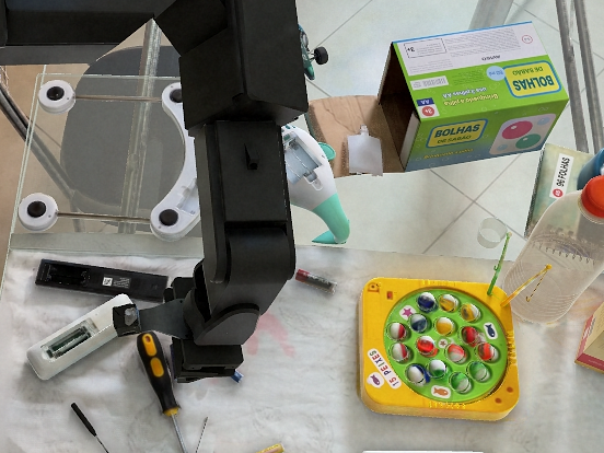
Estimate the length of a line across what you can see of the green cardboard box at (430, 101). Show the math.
True span ≈ 31.6 cm
Opposite edges: (306, 121), (560, 81)
Span in pixels = sqrt((560 - 306)^2 + (121 - 81)^2) = 257 px
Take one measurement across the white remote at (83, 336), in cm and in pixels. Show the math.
True span ≈ 4.0 cm
Opposite edges: (74, 321), (92, 351)
Span in pixels = sqrt((92 - 74)^2 + (351 - 321)^2) = 35 px
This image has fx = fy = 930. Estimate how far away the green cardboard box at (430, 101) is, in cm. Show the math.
Depth = focal length * true span / span in pixels = 930 * 31.6 / 257 = 114.4 cm
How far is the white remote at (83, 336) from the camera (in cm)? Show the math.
Depth = focal length * true span / span in pixels = 930 * 4.0 / 35 = 106.3 cm
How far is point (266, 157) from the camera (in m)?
0.88
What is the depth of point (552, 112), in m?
1.15
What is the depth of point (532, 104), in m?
1.13
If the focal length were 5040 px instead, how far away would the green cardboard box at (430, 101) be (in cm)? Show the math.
Depth = focal length * true span / span in pixels = 5040 * 31.6 / 257 = 619.7 cm
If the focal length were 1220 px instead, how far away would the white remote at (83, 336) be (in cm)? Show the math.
Depth = focal length * true span / span in pixels = 1220 * 4.0 / 35 = 139.4 cm
